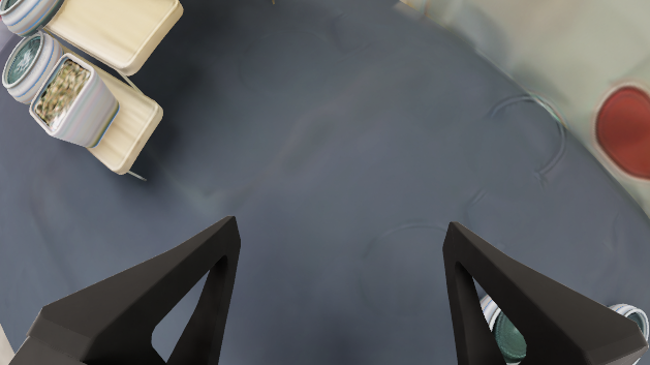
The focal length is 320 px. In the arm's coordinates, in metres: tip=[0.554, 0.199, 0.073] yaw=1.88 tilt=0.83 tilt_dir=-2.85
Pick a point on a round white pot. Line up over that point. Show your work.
Round white pot: at (29, 9)
Spot straight below the gripper: (339, 247)
Offset right in the picture ~ -0.231 m
Offset up in the picture ~ 0.132 m
Picture right, in the arm's axes = (cos(yaw), sin(yaw)) = (cos(1.88), sin(1.88)) = (-0.304, 0.953)
Picture up, in the arm's axes = (-sin(yaw), cos(yaw)) = (-0.953, -0.304)
Move = offset right * picture right + offset up * picture up = -0.231 * (-0.304, 0.953) + 0.132 * (-0.953, -0.304) = (-0.056, -0.260) m
Goal = tip + move = (0.554, 0.199) + (-0.056, -0.260) = (0.498, -0.061) m
Length of the move = sqrt((-0.056)**2 + (-0.260)**2) = 0.266 m
Lined up already (within 0.02 m)? 0.266 >= 0.02, so no
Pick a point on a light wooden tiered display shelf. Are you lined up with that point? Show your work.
Light wooden tiered display shelf: at (100, 28)
Spot straight below the gripper: (339, 247)
Offset right in the picture ~ -0.161 m
Offset up in the picture ~ 0.118 m
Picture right, in the arm's axes = (cos(yaw), sin(yaw)) = (cos(1.88), sin(1.88)) = (-0.304, 0.953)
Picture up, in the arm's axes = (-sin(yaw), cos(yaw)) = (-0.953, -0.304)
Move = offset right * picture right + offset up * picture up = -0.161 * (-0.304, 0.953) + 0.118 * (-0.953, -0.304) = (-0.064, -0.189) m
Goal = tip + move = (0.554, 0.199) + (-0.064, -0.189) = (0.490, 0.010) m
Length of the move = sqrt((-0.064)**2 + (-0.189)**2) = 0.200 m
Lined up (within 0.02 m)? 0.200 >= 0.02, so no
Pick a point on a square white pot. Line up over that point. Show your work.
Square white pot: at (64, 105)
Spot straight below the gripper: (339, 247)
Offset right in the picture ~ -0.174 m
Offset up in the picture ~ 0.064 m
Picture right, in the arm's axes = (cos(yaw), sin(yaw)) = (cos(1.88), sin(1.88)) = (-0.304, 0.953)
Picture up, in the arm's axes = (-sin(yaw), cos(yaw)) = (-0.953, -0.304)
Move = offset right * picture right + offset up * picture up = -0.174 * (-0.304, 0.953) + 0.064 * (-0.953, -0.304) = (-0.008, -0.185) m
Goal = tip + move = (0.554, 0.199) + (-0.008, -0.185) = (0.546, 0.014) m
Length of the move = sqrt((-0.008)**2 + (-0.185)**2) = 0.185 m
Lined up already (within 0.02 m)? 0.185 >= 0.02, so no
